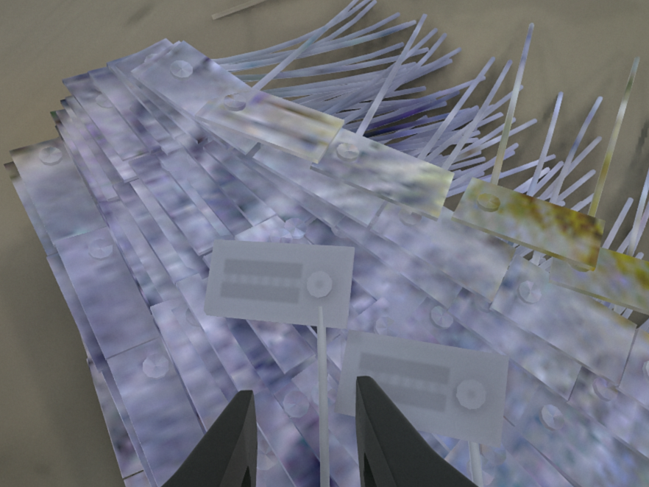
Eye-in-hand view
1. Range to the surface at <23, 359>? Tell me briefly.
Approximately 19.8 centimetres.
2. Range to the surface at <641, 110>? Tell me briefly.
Approximately 24.8 centimetres.
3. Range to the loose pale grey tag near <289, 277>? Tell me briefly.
Approximately 13.2 centimetres.
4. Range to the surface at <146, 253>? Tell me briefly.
Approximately 14.6 centimetres.
